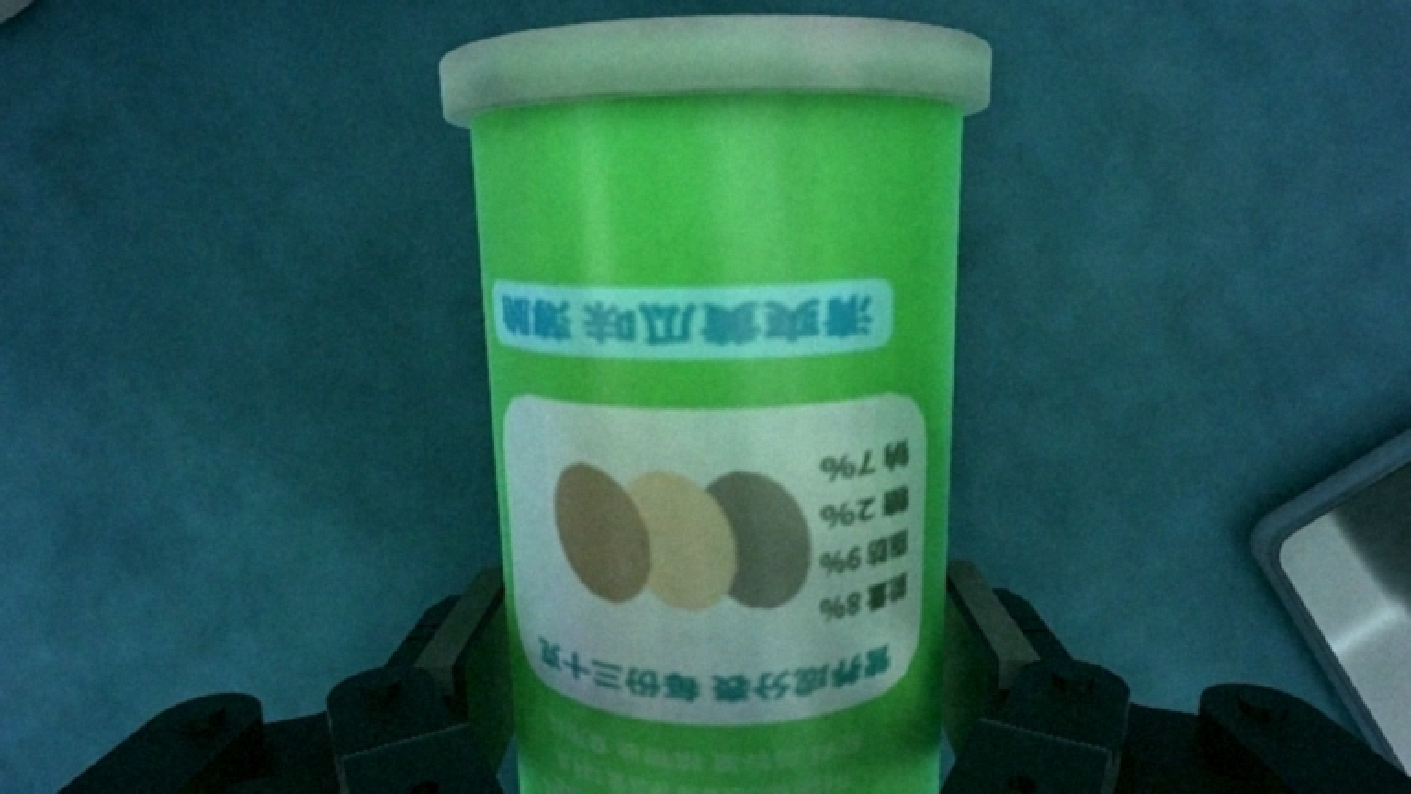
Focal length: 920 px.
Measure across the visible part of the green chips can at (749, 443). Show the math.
Physical size ≈ 5.7 cm
Edges: (494, 443), (949, 443)
Size in pixels = 949 - 494 = 455 px
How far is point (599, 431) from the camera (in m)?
0.103
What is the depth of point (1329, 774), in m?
0.088
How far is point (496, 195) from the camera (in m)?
0.108
